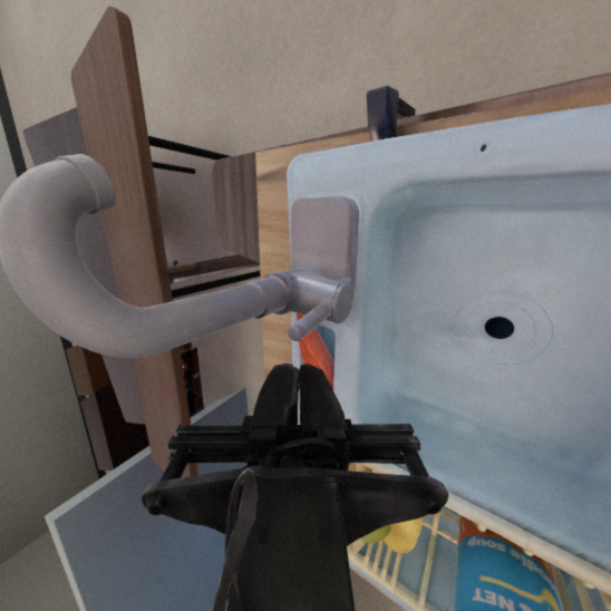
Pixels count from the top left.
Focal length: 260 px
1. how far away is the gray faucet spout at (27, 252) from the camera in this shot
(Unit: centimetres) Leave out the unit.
8
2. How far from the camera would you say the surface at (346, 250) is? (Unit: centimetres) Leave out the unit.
18
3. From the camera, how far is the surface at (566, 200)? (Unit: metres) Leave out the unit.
0.15
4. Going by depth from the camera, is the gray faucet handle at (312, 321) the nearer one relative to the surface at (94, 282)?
No.
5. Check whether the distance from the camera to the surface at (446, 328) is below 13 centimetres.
No.
